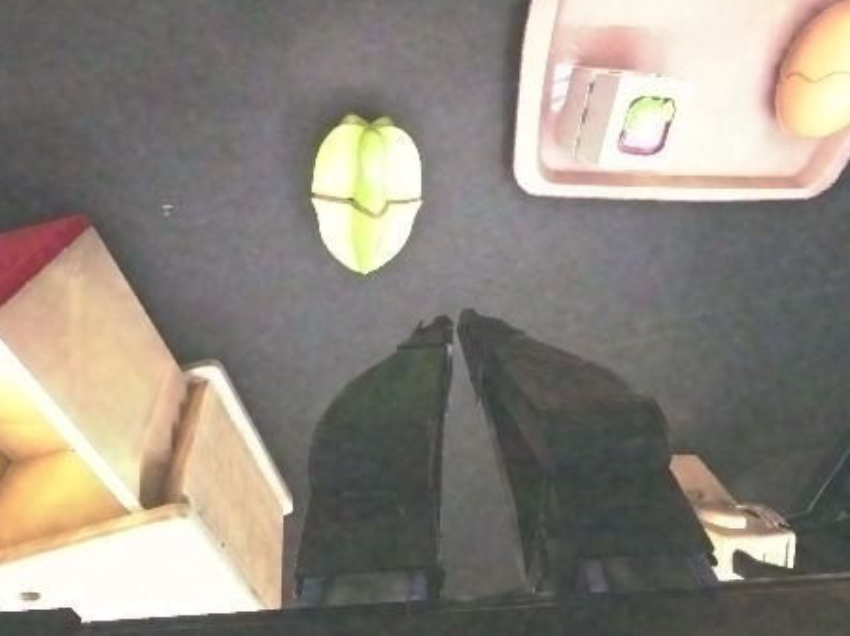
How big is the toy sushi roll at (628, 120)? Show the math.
Actual size ≈ 4.2 cm
Edges: (587, 111), (678, 132)
Apparent size = √((678 − 587)² + (132 − 111)²) = 93 px
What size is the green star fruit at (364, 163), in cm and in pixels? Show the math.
Actual size ≈ 4.6 cm
Edges: (315, 161), (421, 167)
Apparent size = √((421 − 315)² + (167 − 161)²) = 106 px
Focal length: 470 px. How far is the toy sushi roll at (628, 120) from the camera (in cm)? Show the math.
Depth = focal length × actual size / apparent size = 470 × 4.2 / 93 = 21.2 cm
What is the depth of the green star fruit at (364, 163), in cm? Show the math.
Depth = focal length × actual size / apparent size = 470 × 4.6 / 106 = 20.4 cm
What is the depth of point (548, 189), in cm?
25.2
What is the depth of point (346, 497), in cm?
7.5
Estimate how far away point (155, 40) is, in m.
0.19
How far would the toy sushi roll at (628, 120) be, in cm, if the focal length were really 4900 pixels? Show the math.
Depth = focal length × actual size / apparent size = 4900 × 4.2 / 93 = 221.3 cm
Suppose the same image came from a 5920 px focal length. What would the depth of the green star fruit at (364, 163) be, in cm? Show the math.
Depth = focal length × actual size / apparent size = 5920 × 4.6 / 106 = 256.9 cm
